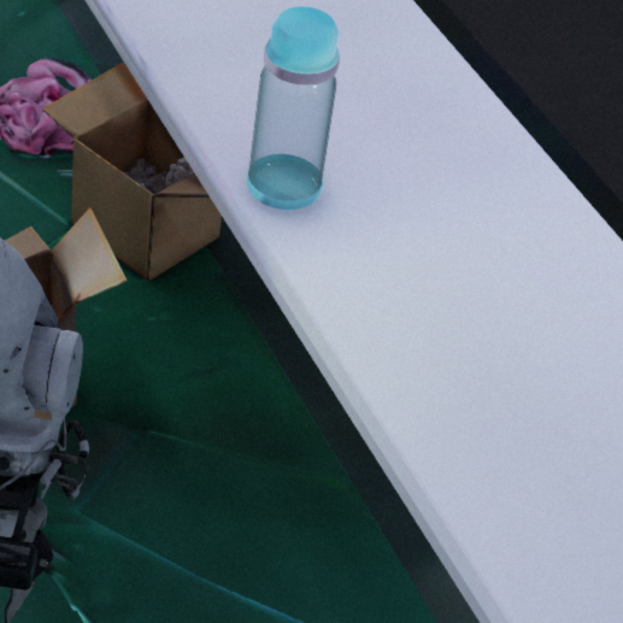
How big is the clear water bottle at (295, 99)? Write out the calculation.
Real span ≈ 19.1 cm
Edge pixels: (281, 209), (308, 7)
Apparent span = √((308 − 281)² + (209 − 7)²) = 204 px
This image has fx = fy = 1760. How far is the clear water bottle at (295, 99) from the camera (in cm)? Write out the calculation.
Depth = focal length × real span / apparent span = 1760 × 19.1 / 204 = 164.8 cm
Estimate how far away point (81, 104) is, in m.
2.258
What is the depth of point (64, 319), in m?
1.958
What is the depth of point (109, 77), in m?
2.299
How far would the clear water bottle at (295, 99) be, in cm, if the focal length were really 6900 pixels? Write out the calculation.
Depth = focal length × real span / apparent span = 6900 × 19.1 / 204 = 646.0 cm
